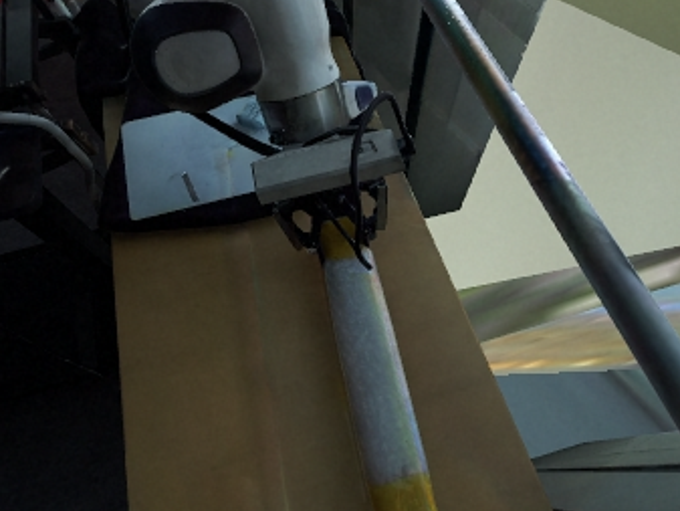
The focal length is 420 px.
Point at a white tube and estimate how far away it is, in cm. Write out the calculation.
Location: (370, 324)
Edge pixels: (357, 440), (417, 425)
Size in pixels = √((417 − 357)² + (440 − 425)²) = 62 px
Actual size ≈ 6.6 cm
Distance = focal length × actual size ÷ size in pixels = 420 × 6.6 ÷ 62 = 44.7 cm
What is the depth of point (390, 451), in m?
0.43
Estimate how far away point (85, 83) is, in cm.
71.6
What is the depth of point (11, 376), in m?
1.04
